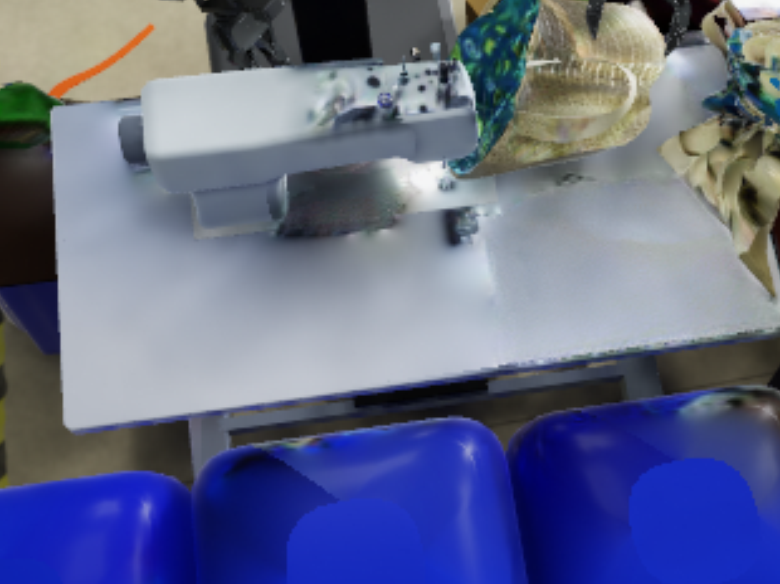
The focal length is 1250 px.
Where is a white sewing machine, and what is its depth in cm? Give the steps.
Position in the image: (262, 159)
Edge pixels: (148, 164), (477, 121)
Size in the image = √((477 − 148)² + (164 − 121)²) = 332 px
Actual size ≈ 50.5 cm
Distance from the camera = focal length × actual size ÷ size in the image = 1250 × 50.5 ÷ 332 = 190.1 cm
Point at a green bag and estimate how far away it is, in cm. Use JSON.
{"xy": [28, 114], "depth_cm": 228.7}
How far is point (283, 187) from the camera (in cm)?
207.9
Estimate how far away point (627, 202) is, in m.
2.169
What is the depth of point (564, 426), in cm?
201.5
